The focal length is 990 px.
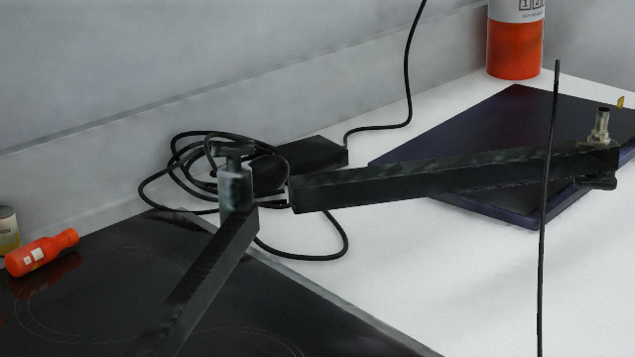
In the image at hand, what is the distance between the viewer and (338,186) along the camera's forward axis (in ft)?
2.621

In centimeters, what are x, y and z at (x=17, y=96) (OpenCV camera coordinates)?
(-32.2, -8.8, 106.0)

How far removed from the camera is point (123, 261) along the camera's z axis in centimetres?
103.0

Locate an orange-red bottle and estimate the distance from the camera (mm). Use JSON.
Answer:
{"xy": [39, 249], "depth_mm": 1012}

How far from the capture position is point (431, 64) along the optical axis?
4.829ft

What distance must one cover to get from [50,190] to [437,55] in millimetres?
636

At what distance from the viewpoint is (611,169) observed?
2.784 ft

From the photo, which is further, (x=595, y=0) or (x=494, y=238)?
(x=595, y=0)

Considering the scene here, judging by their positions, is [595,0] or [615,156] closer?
[615,156]

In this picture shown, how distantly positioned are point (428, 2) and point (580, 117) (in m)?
0.301

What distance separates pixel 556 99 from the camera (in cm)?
80.1

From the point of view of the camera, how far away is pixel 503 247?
1036 millimetres

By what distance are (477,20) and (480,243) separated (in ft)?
1.860

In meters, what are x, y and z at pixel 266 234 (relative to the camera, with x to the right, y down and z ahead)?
(-0.056, 0.061, 1.082)

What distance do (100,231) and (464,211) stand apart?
0.406 metres

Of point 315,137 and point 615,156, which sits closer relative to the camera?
point 615,156

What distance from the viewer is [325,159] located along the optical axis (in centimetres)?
121.0

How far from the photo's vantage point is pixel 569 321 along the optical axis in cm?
90.6
